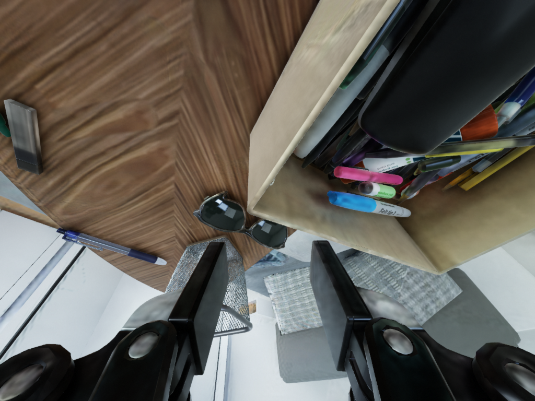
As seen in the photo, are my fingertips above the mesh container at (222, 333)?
yes
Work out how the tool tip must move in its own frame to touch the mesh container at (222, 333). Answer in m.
0.063 metres left, then 0.206 metres down, then 0.111 metres forward
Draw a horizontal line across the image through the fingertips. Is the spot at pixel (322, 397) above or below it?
below
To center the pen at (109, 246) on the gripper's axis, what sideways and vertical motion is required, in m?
0.228 metres left, then 0.098 metres down
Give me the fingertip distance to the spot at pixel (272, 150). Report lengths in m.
0.056 metres
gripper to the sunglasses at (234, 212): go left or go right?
left
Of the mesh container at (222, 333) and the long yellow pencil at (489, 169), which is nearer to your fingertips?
the long yellow pencil
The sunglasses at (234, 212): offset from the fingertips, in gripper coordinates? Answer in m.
0.041 metres left, then 0.036 metres down, then 0.141 metres forward
